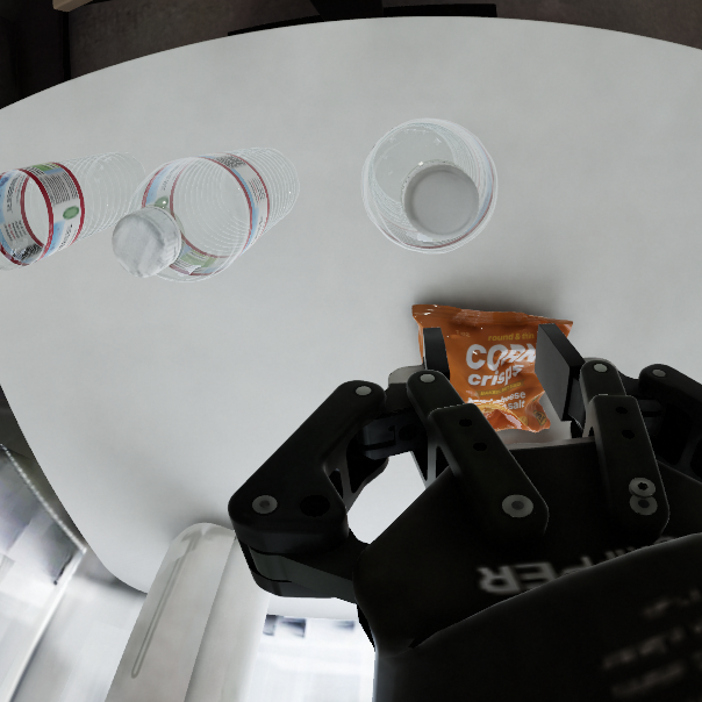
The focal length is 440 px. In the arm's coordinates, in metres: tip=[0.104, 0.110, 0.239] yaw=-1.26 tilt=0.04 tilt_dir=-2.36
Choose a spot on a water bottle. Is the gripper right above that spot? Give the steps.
Water bottle: pixel (195, 191)
Where the gripper would land: (437, 231)
Offset right in the picture ~ -0.122 m
Offset up in the picture ~ 0.063 m
Picture right, in the arm's axes = (cos(yaw), sin(yaw)) = (cos(-1.26), sin(-1.26)) = (0.306, -0.952)
Picture up, in the arm's axes = (-sin(yaw), cos(yaw)) = (0.952, 0.306)
Move = offset right * picture right + offset up * picture up = -0.122 * (0.306, -0.952) + 0.063 * (0.952, 0.306) = (0.023, 0.135) m
New position = tip + move = (0.104, 0.110) + (0.023, 0.135) = (0.127, 0.245) m
Length of the move = sqrt(0.023**2 + 0.135**2) = 0.137 m
Lined up (within 0.02 m)? 0.137 >= 0.02, so no
